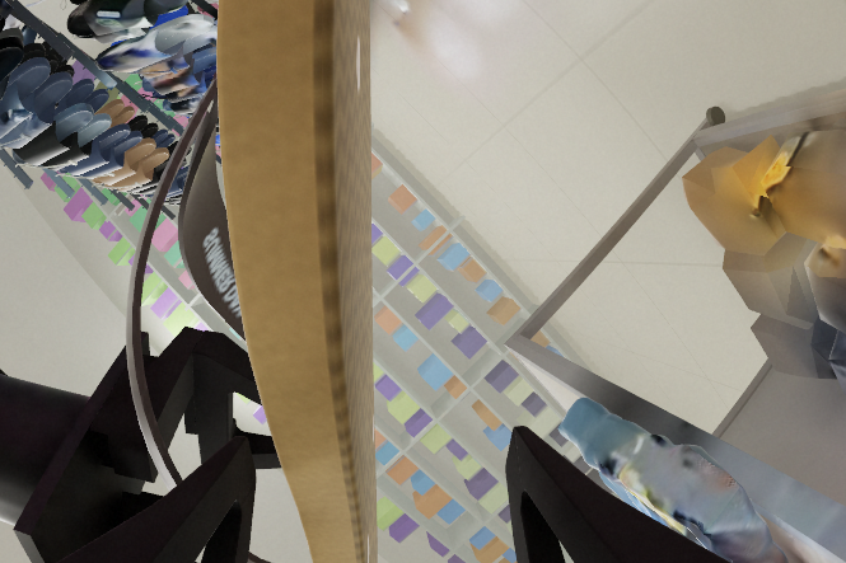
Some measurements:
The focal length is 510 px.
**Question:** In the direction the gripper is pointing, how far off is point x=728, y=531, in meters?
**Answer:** 0.081 meters

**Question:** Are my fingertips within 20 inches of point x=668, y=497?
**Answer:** yes

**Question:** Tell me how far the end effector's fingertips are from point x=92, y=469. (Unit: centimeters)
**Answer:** 10.3 centimeters

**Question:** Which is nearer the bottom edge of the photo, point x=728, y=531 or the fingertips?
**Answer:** point x=728, y=531

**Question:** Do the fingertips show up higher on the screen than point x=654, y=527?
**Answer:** yes

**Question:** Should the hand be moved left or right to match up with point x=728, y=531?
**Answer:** right

